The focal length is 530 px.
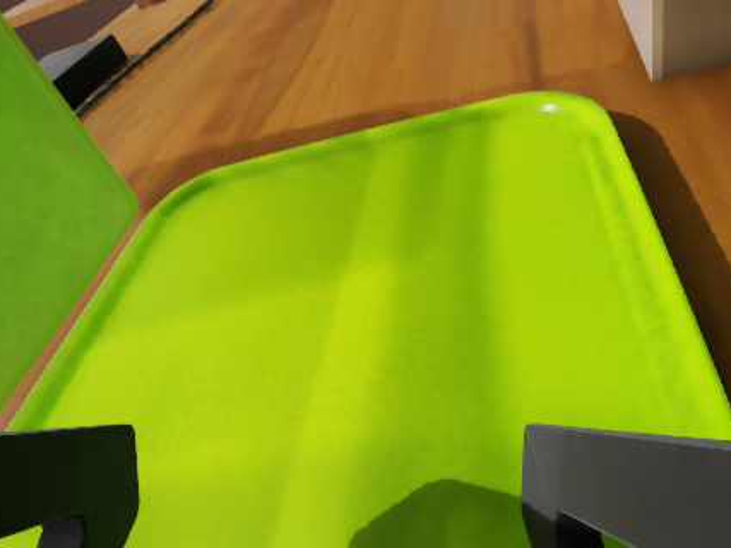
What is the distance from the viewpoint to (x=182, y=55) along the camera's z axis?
1.264 ft

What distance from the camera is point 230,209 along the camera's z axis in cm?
18.5

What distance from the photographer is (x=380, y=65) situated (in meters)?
0.252

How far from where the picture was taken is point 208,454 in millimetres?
114

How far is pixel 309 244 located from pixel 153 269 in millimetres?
57

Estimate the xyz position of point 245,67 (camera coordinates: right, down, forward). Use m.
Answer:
(-0.071, -0.123, 0.318)

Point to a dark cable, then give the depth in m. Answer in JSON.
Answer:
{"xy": [168, 36], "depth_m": 0.426}

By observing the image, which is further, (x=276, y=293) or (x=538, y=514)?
(x=276, y=293)

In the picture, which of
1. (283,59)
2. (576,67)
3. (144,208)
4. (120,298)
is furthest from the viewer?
(283,59)

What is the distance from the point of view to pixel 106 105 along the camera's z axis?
360 mm

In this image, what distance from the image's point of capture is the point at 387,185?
0.533 ft

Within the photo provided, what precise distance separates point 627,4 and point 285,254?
0.156m

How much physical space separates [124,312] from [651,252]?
14.4 centimetres

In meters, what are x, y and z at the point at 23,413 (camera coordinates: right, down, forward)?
(-0.090, 0.036, 0.140)

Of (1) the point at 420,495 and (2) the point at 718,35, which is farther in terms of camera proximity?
(2) the point at 718,35

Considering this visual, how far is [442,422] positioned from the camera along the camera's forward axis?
10.0 cm

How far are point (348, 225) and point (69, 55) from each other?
37.3 centimetres

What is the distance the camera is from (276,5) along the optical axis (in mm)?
395
